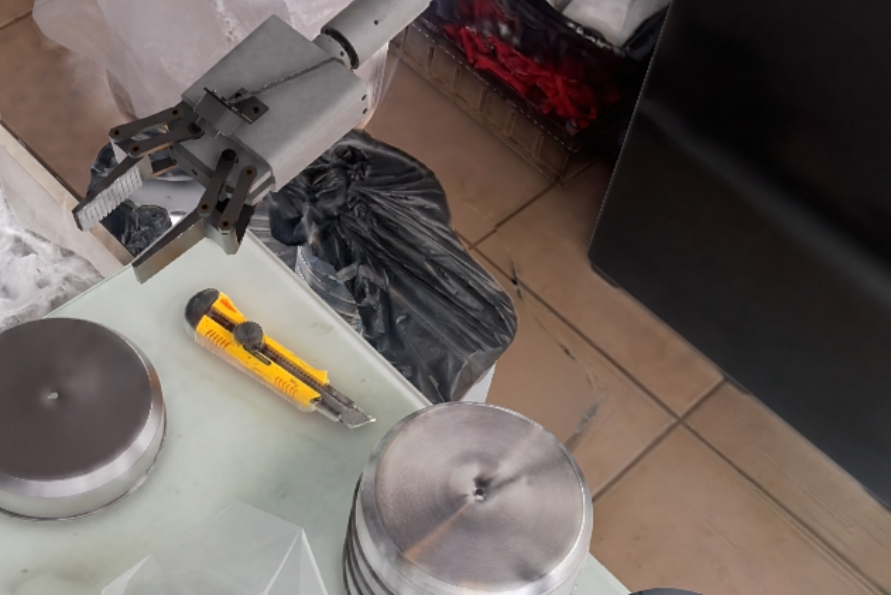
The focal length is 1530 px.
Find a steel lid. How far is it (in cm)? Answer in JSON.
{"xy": [497, 454], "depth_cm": 99.3}
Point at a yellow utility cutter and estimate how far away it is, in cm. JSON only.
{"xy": [201, 315], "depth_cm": 115.4}
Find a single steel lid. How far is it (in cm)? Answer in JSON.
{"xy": [93, 447], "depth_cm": 104.4}
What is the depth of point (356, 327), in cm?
178.5
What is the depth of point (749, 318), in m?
2.032
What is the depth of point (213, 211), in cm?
104.3
